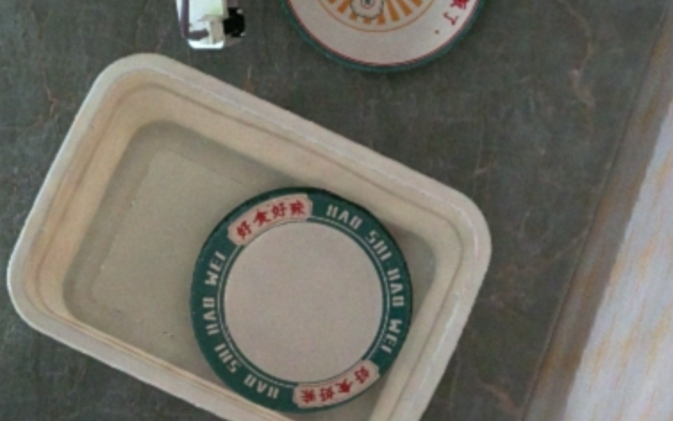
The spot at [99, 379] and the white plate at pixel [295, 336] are 0.17 m apart.
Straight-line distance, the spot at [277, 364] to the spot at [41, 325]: 0.24 m.
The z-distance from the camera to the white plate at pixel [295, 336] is 1.93 m.
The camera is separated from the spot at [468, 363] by 1.96 m.
